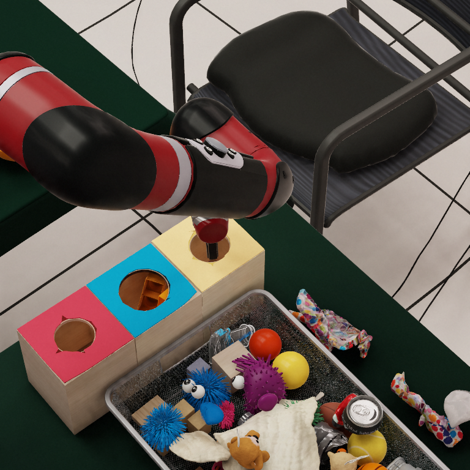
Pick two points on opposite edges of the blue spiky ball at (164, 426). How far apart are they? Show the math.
Actual span ≈ 6.3 cm
Edge pixels: (148, 441), (179, 414)
Span in the image = √((179 − 148)² + (441 − 414)²) = 41 px
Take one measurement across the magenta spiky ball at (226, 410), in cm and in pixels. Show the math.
Actual span ≈ 4.6 cm
Edge pixels: (225, 428), (227, 400)
Span in the image = √((227 − 225)² + (428 − 400)²) = 28 px
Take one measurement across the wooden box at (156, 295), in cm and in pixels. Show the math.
Actual span ≈ 12.8 cm
Edge pixels: (118, 321), (185, 277)
Span in the image = √((185 − 118)² + (321 − 277)²) = 80 px
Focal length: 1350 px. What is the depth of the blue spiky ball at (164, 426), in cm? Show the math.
Distance = focal length × actual span ÷ span in the image = 1350 × 6.3 ÷ 41 = 207.4 cm
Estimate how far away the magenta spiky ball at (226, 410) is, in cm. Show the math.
Distance = focal length × actual span ÷ span in the image = 1350 × 4.6 ÷ 28 = 221.8 cm
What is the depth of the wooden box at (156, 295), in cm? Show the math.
Distance = focal length × actual span ÷ span in the image = 1350 × 12.8 ÷ 80 = 216.0 cm
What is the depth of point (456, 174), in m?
3.366
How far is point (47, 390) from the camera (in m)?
2.082
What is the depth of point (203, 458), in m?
1.983
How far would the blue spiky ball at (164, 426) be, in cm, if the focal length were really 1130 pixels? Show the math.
Distance = focal length × actual span ÷ span in the image = 1130 × 6.3 ÷ 41 = 173.6 cm
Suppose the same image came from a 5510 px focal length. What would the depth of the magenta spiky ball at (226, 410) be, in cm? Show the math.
Distance = focal length × actual span ÷ span in the image = 5510 × 4.6 ÷ 28 = 905.2 cm
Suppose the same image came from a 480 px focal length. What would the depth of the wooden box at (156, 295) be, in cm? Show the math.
Distance = focal length × actual span ÷ span in the image = 480 × 12.8 ÷ 80 = 76.8 cm
